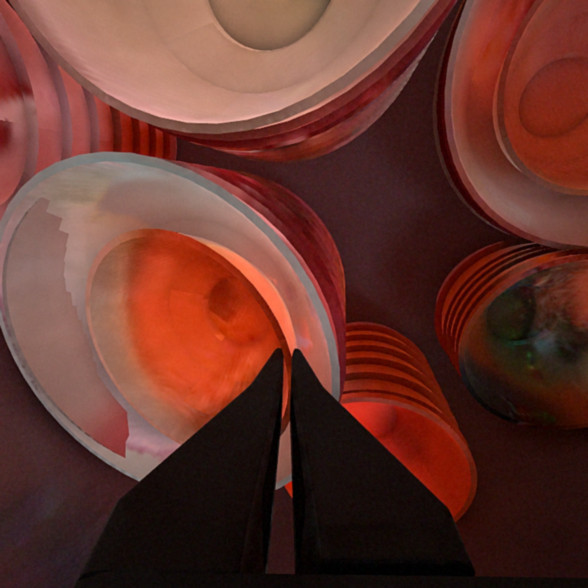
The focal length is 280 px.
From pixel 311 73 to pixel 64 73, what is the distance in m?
0.11

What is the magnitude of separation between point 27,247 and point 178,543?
0.498ft

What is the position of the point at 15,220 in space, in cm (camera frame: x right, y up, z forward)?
(-11.5, 3.0, 11.8)

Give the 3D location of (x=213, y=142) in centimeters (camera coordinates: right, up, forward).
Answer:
(-3.1, 5.9, 11.1)

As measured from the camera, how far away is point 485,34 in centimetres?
15.4

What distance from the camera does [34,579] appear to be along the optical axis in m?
0.13

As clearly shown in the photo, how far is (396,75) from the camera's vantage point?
0.328ft

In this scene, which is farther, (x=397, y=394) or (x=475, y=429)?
(x=475, y=429)

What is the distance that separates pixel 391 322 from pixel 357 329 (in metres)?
0.07

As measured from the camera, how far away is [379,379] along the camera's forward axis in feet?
0.55

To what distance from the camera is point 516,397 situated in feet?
0.62

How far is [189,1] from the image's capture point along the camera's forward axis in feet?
0.44

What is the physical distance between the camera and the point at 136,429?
172mm

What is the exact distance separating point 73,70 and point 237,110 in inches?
2.17

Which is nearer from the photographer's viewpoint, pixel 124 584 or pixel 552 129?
pixel 124 584

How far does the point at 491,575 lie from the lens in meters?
0.15

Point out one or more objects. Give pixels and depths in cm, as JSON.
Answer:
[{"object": "bowl", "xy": [487, 289], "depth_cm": 15.8}]

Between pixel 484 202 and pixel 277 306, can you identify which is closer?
pixel 277 306
